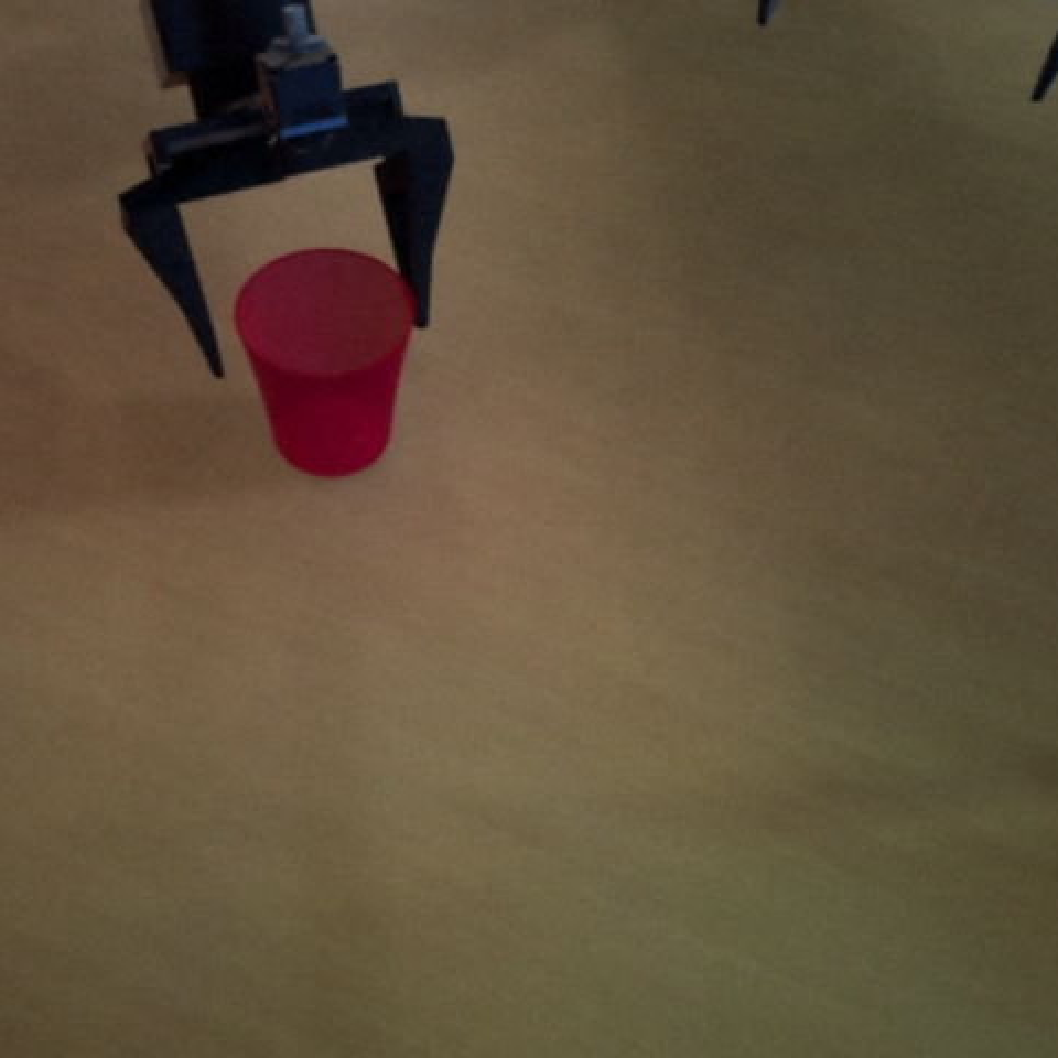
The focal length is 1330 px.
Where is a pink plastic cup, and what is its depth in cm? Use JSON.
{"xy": [327, 331], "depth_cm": 61.7}
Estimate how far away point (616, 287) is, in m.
0.693
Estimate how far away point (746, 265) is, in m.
0.704
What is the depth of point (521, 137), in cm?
76.4
